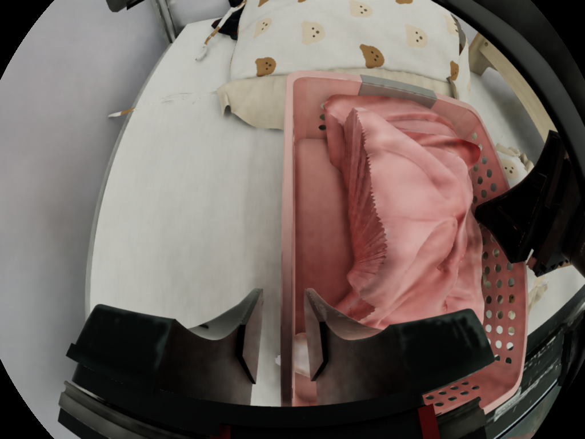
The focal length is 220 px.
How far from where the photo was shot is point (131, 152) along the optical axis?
0.755 feet

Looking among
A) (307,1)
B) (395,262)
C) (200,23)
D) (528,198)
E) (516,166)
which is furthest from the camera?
(200,23)

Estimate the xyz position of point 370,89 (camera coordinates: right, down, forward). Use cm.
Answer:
(7.0, -11.6, 16.7)

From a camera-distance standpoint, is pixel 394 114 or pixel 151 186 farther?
pixel 151 186

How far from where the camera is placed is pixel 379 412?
0.77 inches

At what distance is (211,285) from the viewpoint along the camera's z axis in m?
0.188

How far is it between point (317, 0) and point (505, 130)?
431mm

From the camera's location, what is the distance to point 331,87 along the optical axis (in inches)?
6.74

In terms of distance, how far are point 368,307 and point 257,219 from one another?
130 mm

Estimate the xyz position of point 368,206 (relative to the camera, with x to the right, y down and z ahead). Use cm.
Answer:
(3.8, -0.7, 10.7)

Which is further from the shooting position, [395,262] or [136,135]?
[136,135]

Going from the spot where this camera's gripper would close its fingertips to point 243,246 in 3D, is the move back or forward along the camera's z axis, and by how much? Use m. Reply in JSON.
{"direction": "forward", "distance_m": 0.064}

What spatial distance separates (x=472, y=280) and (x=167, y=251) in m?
0.288

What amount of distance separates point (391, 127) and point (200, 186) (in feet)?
0.621

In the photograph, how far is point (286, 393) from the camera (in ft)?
0.302

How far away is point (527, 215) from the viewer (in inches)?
4.09

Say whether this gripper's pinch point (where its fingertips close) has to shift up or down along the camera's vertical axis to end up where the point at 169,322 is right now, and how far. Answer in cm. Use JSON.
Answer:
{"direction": "up", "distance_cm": 2.7}

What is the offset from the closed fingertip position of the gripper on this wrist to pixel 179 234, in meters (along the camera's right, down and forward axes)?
(-0.105, -0.029, 0.065)

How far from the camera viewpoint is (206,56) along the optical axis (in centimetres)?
29.5

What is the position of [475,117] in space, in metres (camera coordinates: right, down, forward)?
(0.199, -0.111, 0.168)

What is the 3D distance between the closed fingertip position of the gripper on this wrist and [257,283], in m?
0.061

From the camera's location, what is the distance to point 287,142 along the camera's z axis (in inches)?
5.39

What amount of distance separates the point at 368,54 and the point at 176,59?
1.087 feet

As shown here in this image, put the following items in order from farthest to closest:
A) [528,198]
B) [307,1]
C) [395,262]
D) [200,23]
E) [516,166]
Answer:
[200,23]
[307,1]
[516,166]
[528,198]
[395,262]

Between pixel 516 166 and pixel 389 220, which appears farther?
pixel 516 166

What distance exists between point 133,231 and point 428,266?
261 millimetres

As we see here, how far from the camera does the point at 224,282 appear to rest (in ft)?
0.621
